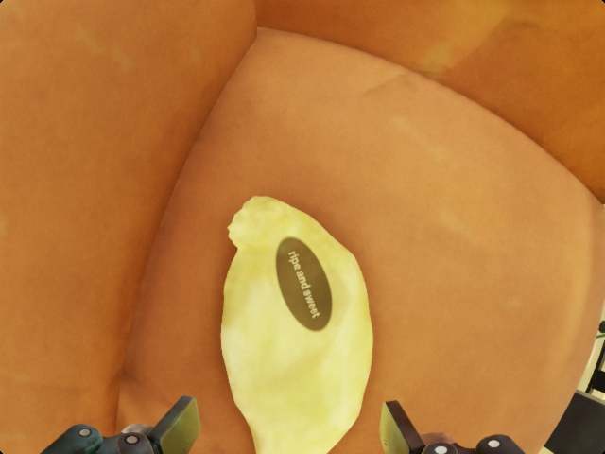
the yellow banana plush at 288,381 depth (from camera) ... 12 cm
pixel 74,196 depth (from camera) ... 9 cm
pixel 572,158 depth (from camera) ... 17 cm
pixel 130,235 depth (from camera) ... 14 cm
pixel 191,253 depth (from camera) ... 17 cm
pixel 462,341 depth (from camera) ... 16 cm
